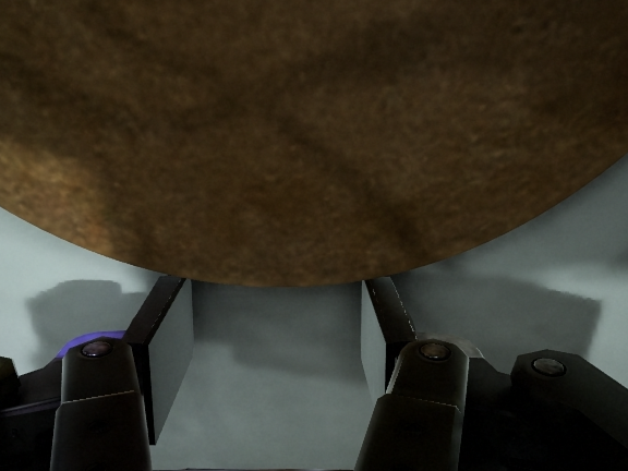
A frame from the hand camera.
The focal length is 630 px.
In this picture, how far from the camera is the surface at (429, 279), in m? Tell me briefly.
Answer: Somewhere near 0.156 m.
In this picture, how far from the camera is the surface at (86, 161), in m? Tell me briefly.
Answer: Somewhere near 0.130 m.
In this picture, how far from the camera is the surface at (207, 300), in m? Tell me briefly.
Answer: Somewhere near 0.159 m.
In this picture, how far from the camera is the surface at (535, 108), in m? Tell me briefly.
Answer: Somewhere near 0.126 m.
In this picture, how far from the camera is the surface at (570, 167), in m? Tell me briefly.
Answer: Somewhere near 0.133 m.
